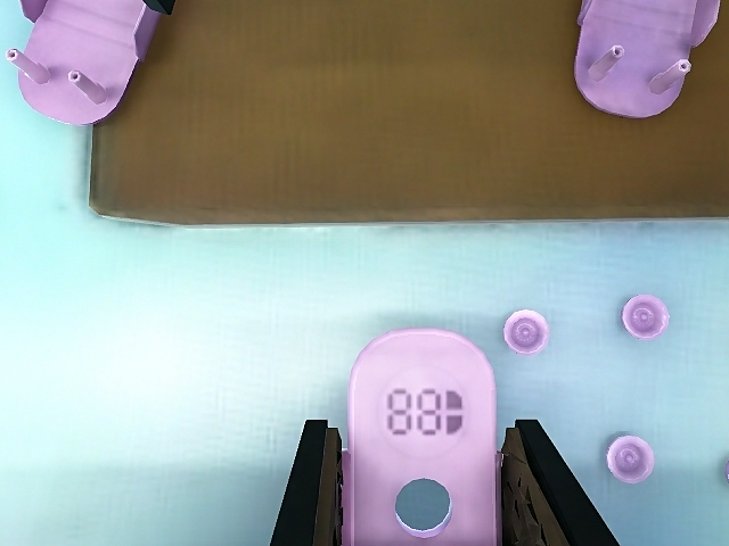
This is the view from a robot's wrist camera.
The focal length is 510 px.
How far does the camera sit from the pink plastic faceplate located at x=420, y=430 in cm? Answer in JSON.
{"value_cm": 9.4}

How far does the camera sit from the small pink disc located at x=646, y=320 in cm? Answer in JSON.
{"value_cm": 12.9}

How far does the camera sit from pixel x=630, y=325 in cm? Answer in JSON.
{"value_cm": 12.8}

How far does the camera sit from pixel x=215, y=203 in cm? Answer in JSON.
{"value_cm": 12.8}

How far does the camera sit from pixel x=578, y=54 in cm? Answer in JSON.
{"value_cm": 12.8}

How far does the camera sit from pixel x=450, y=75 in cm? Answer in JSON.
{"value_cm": 13.1}

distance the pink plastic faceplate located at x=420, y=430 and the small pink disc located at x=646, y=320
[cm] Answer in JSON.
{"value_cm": 7.2}

